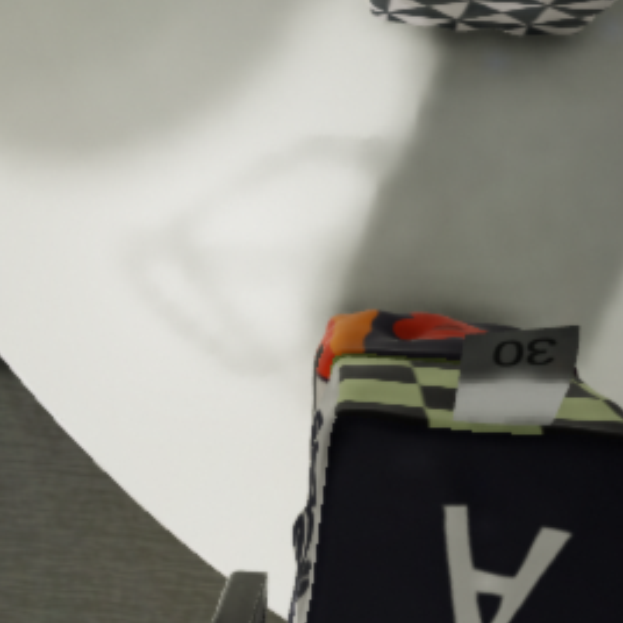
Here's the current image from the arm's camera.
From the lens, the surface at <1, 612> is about 1136 millimetres away.
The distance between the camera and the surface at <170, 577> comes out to 1113 millimetres.
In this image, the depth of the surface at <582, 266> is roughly 310 millimetres.
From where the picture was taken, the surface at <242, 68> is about 310 millimetres away.
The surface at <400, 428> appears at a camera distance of 162 millimetres.
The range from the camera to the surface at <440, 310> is 315 millimetres.
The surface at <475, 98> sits 306 millimetres from the camera.
